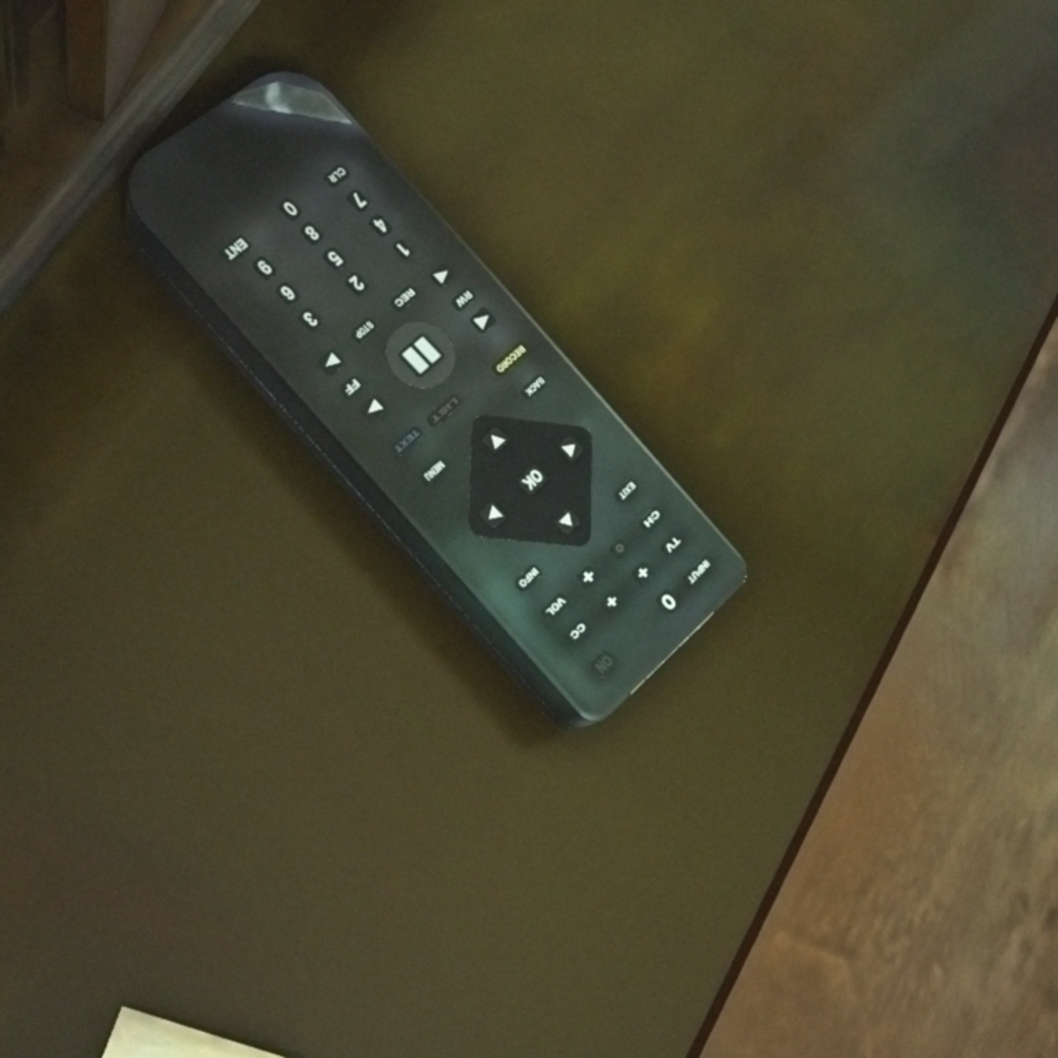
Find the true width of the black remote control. approx. 2.3 inches
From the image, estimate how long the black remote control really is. approx. 6.2 inches
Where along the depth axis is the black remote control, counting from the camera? approx. 13.2 inches
